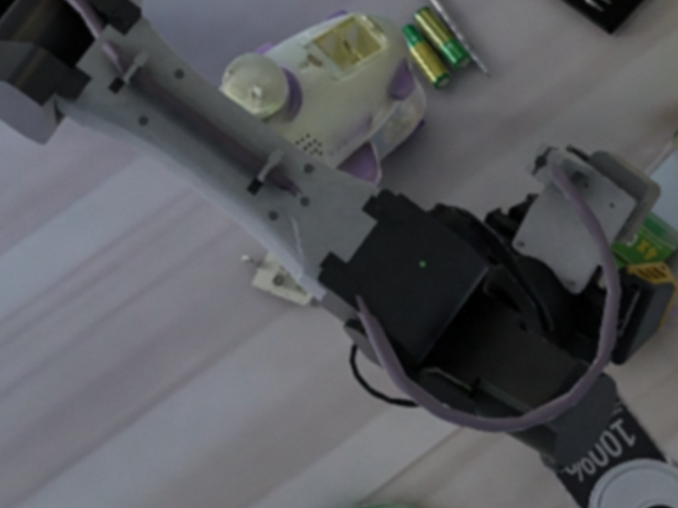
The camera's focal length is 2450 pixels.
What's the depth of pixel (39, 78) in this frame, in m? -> Approx. 1.3 metres
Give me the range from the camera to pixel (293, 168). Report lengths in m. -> Approx. 1.3 metres
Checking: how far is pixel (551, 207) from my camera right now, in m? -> Approx. 1.4 metres
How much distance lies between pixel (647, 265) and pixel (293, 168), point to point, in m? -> Approx. 0.3 metres
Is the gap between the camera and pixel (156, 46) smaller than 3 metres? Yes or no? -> Yes
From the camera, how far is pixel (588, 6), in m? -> Approx. 1.6 metres
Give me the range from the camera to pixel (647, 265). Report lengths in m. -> Approx. 1.5 metres
